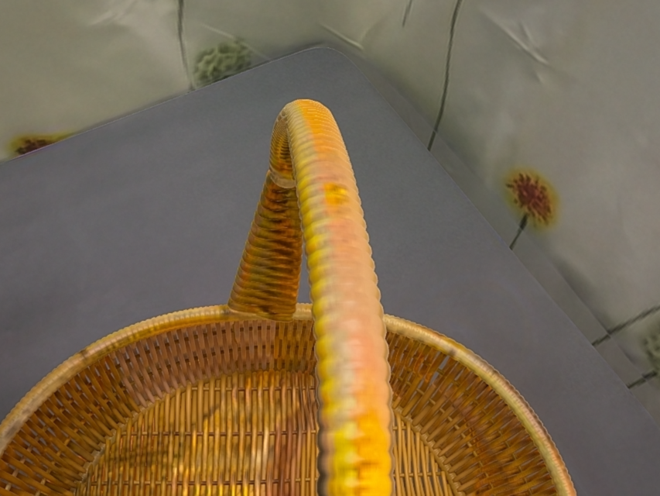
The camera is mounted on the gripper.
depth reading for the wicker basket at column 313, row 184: 119 millimetres
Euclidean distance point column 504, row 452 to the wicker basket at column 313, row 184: 246 millimetres
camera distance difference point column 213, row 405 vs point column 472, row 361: 56 millimetres
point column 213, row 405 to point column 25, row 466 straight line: 99 millimetres
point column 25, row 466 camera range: 301 millimetres
